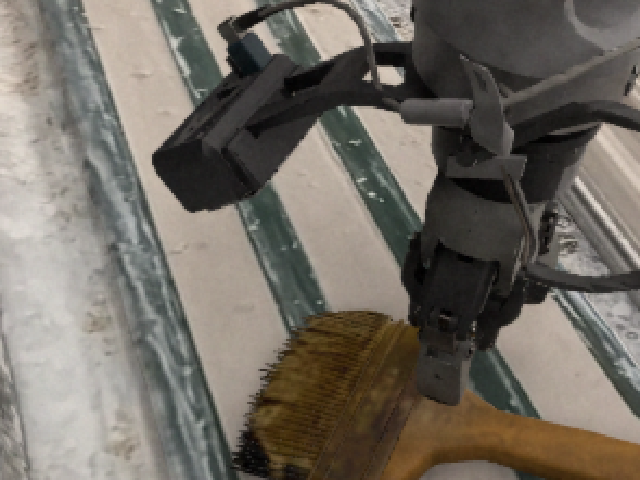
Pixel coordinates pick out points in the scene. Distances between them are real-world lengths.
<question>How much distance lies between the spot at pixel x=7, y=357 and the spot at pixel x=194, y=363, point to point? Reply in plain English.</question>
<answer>The 3D distance between the spot at pixel x=7, y=357 and the spot at pixel x=194, y=363 comes to 106 mm.</answer>
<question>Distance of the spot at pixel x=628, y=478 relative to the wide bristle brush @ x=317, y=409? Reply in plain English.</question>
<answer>The spot at pixel x=628, y=478 lies at a distance from the wide bristle brush @ x=317, y=409 of about 142 mm.</answer>
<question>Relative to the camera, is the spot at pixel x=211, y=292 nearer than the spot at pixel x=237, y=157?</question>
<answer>no</answer>
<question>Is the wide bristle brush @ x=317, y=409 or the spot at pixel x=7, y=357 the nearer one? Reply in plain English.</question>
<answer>The nearer to the camera, of the wide bristle brush @ x=317, y=409 and the spot at pixel x=7, y=357, is the wide bristle brush @ x=317, y=409.</answer>
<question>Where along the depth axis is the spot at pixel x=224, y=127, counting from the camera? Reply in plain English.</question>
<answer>In this image, the depth of the spot at pixel x=224, y=127 is roughly 345 mm.</answer>
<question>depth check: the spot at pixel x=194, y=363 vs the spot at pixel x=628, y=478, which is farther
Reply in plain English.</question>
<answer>Of the spot at pixel x=194, y=363 and the spot at pixel x=628, y=478, the one with the larger depth is the spot at pixel x=194, y=363.</answer>
